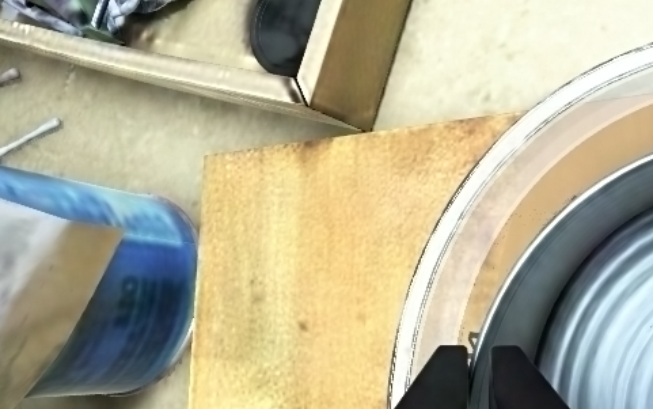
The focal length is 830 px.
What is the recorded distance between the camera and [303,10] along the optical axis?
0.263m

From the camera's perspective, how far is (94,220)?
0.259 meters

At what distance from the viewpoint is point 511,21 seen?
0.238 metres

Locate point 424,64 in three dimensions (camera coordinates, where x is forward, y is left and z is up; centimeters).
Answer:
(25.4, -3.0, 4.3)

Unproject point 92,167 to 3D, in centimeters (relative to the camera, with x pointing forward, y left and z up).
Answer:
(33.1, 8.6, 1.5)

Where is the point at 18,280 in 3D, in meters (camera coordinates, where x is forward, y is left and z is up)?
(0.223, 0.075, -0.018)

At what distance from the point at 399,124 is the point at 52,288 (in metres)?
0.106

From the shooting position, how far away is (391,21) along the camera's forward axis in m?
0.253

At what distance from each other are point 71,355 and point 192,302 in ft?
0.138

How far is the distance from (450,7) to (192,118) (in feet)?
0.347

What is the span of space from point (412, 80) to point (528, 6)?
0.142ft

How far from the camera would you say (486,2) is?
9.62 inches

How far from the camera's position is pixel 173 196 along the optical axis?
305 millimetres

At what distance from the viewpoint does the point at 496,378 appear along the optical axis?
0.105 metres

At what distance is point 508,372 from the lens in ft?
0.347

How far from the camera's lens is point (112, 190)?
284mm
